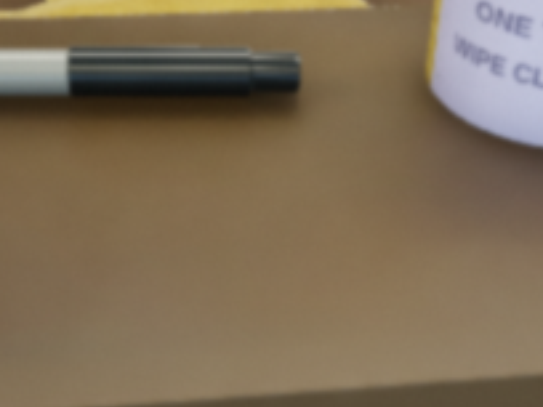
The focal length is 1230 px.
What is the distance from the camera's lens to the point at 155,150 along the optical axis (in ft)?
0.917

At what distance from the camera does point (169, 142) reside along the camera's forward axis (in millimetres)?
282

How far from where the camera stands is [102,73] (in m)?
0.288

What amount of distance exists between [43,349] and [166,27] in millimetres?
127

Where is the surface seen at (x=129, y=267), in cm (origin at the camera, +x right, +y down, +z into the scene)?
(-2.8, 1.3, 24.4)

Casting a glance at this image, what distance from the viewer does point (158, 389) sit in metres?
0.216

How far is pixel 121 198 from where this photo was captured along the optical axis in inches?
10.38

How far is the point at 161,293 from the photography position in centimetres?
23.8

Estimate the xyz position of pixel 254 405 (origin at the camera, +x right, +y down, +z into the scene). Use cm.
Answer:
(-0.3, 3.6, 21.7)

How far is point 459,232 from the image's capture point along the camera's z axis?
0.845ft

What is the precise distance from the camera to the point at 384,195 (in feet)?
0.878

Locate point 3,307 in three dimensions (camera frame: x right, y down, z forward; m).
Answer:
(-0.051, 0.020, 0.233)

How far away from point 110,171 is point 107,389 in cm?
6.9

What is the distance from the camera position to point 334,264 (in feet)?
0.811
